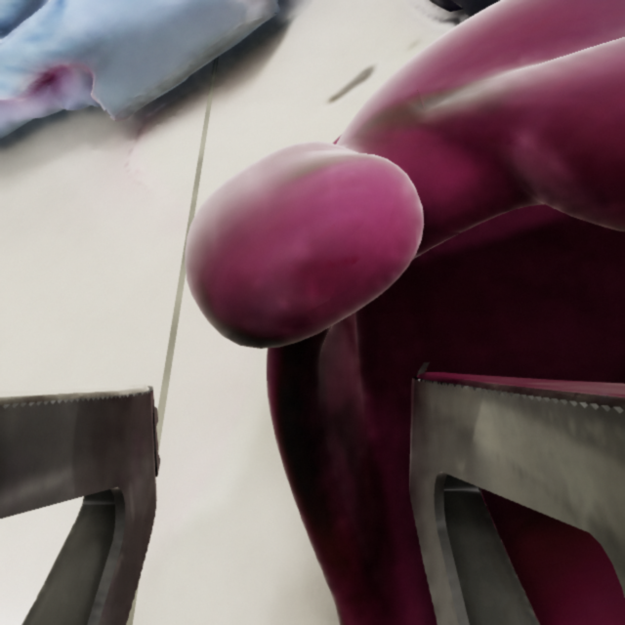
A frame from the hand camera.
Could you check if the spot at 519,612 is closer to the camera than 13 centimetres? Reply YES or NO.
YES
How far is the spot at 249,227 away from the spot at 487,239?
About 8.6 centimetres.
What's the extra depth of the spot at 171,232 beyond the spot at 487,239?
The spot at 171,232 is 7.9 centimetres farther back.
